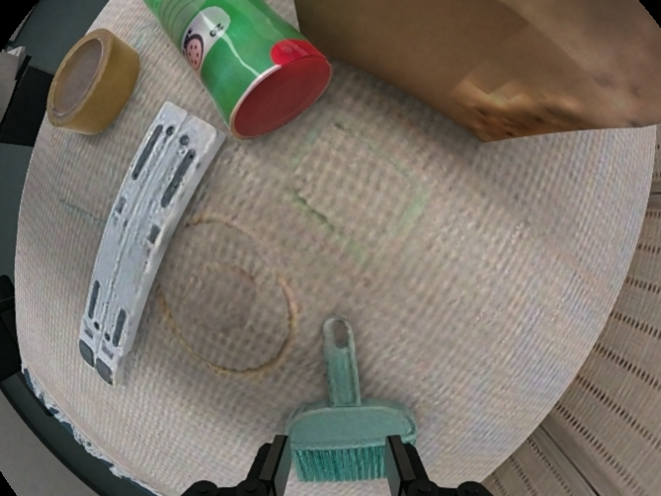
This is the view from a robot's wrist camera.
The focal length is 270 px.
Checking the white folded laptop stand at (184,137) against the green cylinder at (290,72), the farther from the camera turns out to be the white folded laptop stand.
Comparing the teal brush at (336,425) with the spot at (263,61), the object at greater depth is the teal brush at (336,425).
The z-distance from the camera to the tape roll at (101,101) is 15.2 centimetres.
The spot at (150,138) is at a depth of 16.8 centimetres.
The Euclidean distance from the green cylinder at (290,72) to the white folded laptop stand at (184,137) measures 9.7 centimetres.
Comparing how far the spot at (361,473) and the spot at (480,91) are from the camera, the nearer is the spot at (480,91).
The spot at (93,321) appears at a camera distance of 19.1 centimetres.
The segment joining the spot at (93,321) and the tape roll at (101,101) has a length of 20.2 centimetres.
